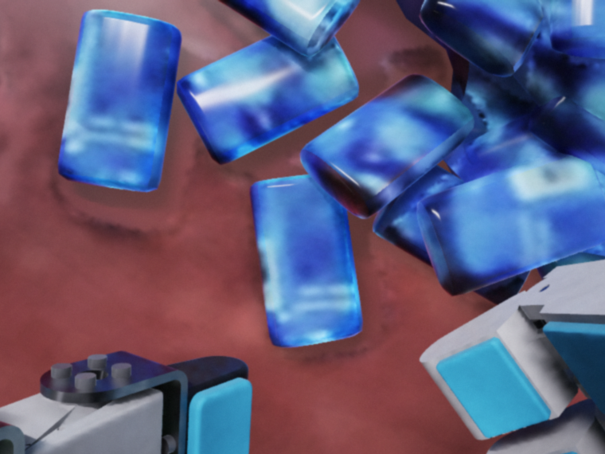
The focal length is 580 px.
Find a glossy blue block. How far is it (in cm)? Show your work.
Position in the image: (311, 230)
Edges: (294, 176), (318, 343)
Size in pixels = sqrt((318 - 294)^2 + (343 - 176)^2) = 169 px
Actual size ≈ 6.2 cm
Depth = focal length * actual size / size in pixels = 580 * 6.2 / 169 = 21.3 cm
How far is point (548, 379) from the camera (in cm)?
13.4
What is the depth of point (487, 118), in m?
0.218
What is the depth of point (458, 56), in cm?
23.2
